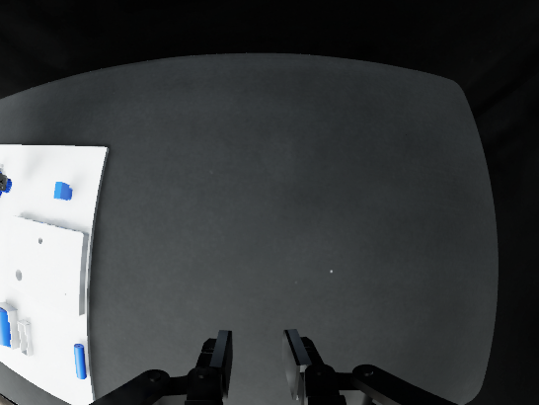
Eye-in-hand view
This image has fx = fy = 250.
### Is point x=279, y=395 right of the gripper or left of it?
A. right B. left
A

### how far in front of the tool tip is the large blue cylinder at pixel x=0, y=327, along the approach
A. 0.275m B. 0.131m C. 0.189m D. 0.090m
D

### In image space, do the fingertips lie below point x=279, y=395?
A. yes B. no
B

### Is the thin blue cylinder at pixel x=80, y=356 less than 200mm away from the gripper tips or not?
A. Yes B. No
B

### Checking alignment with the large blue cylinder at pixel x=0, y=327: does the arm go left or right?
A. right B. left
B

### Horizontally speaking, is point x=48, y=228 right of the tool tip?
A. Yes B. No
B

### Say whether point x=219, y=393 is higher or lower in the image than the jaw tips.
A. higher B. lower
B

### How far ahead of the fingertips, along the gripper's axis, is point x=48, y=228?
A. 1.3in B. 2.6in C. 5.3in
C

